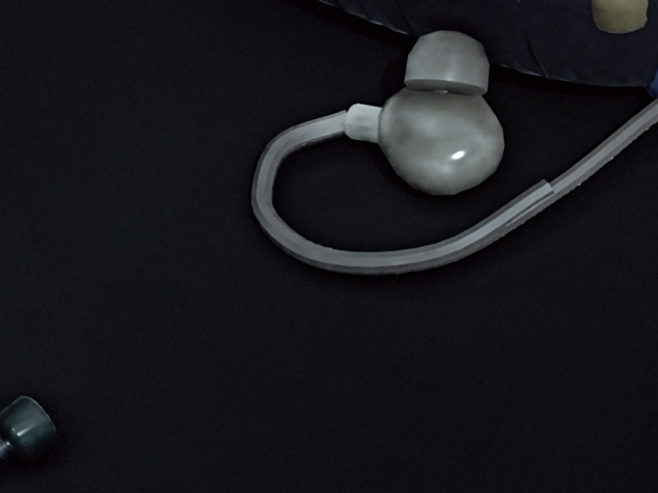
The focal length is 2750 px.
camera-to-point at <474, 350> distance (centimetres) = 39.1
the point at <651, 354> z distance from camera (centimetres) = 38.5
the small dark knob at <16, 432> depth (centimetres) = 38.5
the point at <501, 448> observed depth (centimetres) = 37.9
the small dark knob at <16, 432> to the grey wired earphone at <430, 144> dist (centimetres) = 7.4
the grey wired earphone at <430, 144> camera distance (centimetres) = 40.4
